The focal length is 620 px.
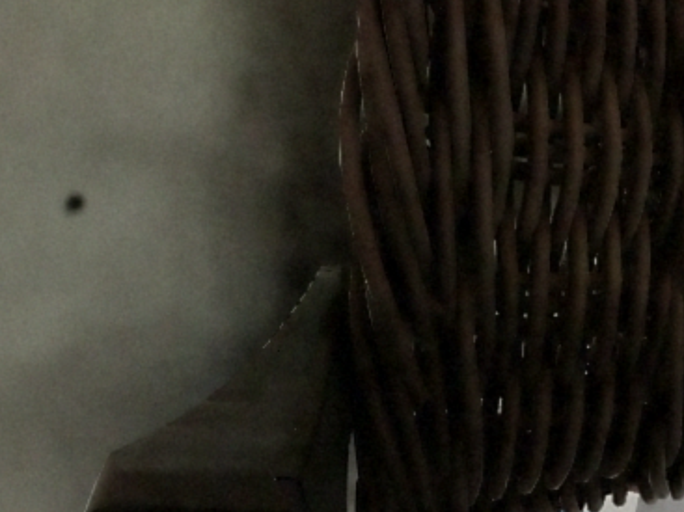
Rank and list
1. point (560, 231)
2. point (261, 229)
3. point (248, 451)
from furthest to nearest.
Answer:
point (261, 229) > point (560, 231) > point (248, 451)

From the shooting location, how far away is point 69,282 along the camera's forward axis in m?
0.085

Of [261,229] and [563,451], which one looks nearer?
[563,451]

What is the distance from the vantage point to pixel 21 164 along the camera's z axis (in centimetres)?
7.6

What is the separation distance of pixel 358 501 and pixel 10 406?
59mm

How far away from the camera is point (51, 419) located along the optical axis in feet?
0.273

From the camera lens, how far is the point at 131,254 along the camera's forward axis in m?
0.093

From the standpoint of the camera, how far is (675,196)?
8.2 cm

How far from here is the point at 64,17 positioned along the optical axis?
77mm

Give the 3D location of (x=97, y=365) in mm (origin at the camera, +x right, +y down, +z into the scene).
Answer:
(-38, 17, 90)

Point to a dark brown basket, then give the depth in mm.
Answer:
(552, 432), 97 mm

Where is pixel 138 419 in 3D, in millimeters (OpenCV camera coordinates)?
(-34, 27, 96)

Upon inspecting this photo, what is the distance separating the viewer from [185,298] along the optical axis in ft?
0.336

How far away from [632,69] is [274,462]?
72mm

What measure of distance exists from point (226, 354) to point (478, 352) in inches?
1.82

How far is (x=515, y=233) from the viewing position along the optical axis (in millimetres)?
91

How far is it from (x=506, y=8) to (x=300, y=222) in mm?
61
